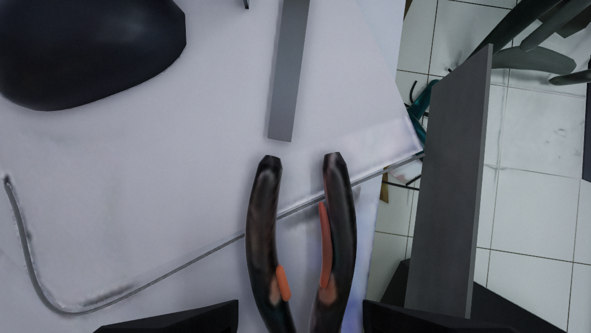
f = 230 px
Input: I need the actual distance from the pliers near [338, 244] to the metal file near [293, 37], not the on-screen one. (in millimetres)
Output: 113
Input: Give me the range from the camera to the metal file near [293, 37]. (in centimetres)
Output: 13.0
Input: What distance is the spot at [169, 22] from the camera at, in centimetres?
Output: 12.1
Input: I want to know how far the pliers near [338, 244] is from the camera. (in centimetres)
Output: 11.4
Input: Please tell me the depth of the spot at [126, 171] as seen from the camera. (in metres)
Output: 0.132
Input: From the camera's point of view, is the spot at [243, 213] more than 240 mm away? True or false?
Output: False
